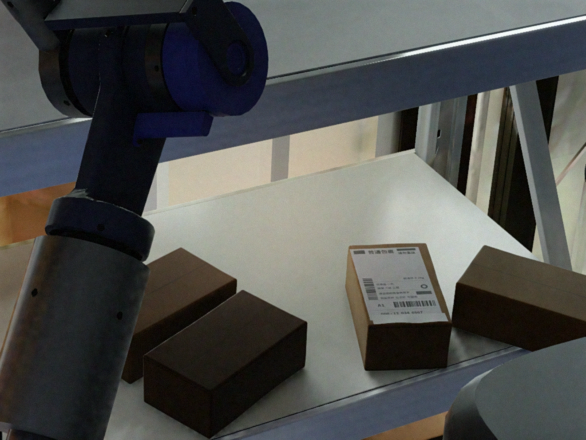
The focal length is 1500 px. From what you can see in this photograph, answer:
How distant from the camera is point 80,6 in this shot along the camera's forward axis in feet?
3.227

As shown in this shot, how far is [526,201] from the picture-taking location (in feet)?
6.992

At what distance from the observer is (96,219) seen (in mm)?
940

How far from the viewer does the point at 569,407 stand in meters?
0.890

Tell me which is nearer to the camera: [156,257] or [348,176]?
[156,257]

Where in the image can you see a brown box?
[245,344]

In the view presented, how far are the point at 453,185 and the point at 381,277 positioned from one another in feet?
1.310

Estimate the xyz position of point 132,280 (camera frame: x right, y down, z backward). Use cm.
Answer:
(-10.1, 3.8, -94.3)

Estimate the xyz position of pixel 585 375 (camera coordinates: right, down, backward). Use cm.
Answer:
(17.9, 9.5, -91.8)

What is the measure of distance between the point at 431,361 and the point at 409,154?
0.436 metres

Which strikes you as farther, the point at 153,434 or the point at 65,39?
the point at 153,434

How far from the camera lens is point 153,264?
153.4cm

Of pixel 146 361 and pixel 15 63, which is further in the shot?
pixel 146 361

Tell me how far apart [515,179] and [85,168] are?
1.214 m

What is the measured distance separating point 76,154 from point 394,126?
956 millimetres

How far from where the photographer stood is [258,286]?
5.280 feet

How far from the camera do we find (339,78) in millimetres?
1243

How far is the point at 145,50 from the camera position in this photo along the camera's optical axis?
957 mm
